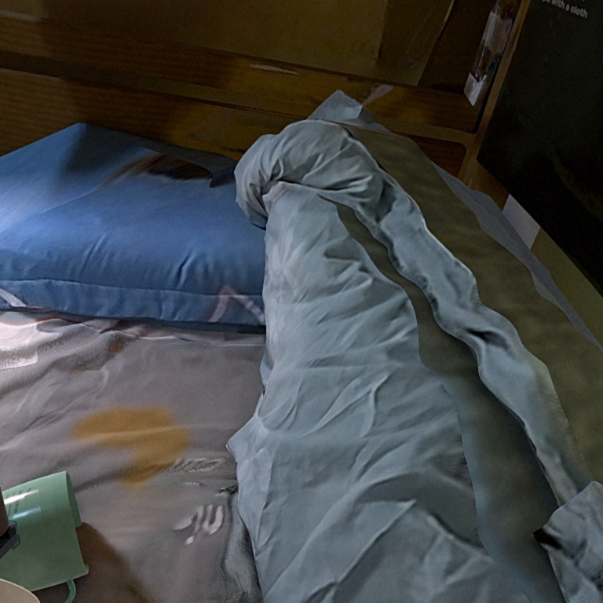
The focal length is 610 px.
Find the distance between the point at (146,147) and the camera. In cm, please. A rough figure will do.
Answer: 110 cm
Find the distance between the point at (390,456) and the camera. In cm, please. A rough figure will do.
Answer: 51 cm
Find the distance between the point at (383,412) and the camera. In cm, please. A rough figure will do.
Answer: 55 cm
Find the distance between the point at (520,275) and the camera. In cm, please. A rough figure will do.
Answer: 73 cm
